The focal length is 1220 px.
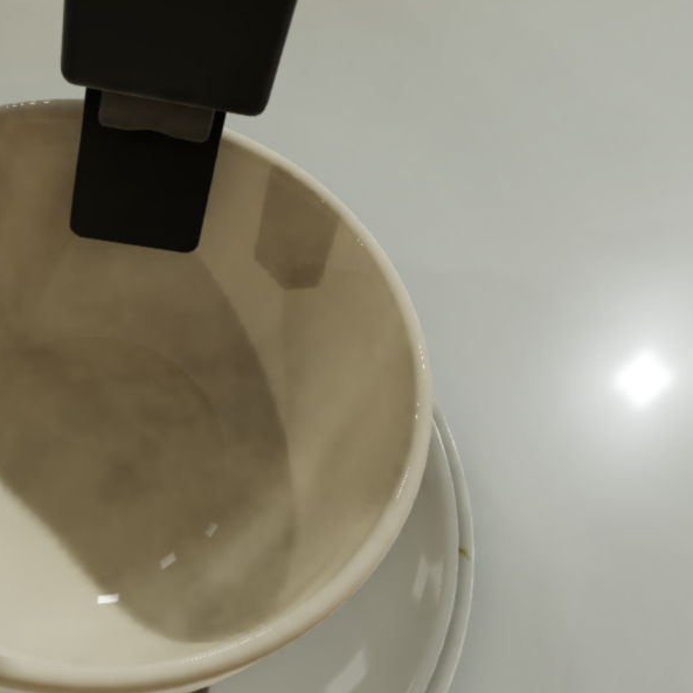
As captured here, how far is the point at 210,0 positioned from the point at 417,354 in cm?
8.0

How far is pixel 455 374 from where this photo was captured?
30.5cm

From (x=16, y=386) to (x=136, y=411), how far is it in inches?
0.95

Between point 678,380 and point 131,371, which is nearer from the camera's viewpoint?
point 131,371

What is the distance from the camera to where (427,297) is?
315mm

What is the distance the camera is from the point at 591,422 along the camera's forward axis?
307mm

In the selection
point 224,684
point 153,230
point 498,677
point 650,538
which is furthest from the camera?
point 650,538

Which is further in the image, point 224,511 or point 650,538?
point 650,538

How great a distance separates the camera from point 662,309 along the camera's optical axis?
33.2 cm

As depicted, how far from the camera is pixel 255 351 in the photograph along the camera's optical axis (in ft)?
0.794

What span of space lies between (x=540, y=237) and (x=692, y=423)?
0.065 m

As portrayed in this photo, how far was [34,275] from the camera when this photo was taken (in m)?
0.238

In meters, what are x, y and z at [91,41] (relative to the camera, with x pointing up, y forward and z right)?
(0.037, 0.148, -0.031)

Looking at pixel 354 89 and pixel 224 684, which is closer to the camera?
pixel 224 684

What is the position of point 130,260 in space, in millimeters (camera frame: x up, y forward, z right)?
(17, 241, -43)

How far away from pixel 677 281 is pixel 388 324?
154 mm

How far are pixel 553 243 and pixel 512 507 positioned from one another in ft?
0.273

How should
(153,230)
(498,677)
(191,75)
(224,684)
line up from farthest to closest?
(498,677)
(224,684)
(153,230)
(191,75)

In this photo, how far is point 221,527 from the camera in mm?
237

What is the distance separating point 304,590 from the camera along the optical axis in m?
0.198

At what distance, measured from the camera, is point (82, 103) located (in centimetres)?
21.5

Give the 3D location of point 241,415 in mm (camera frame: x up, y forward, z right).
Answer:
(-14, 245, -21)

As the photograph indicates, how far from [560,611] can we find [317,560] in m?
0.090
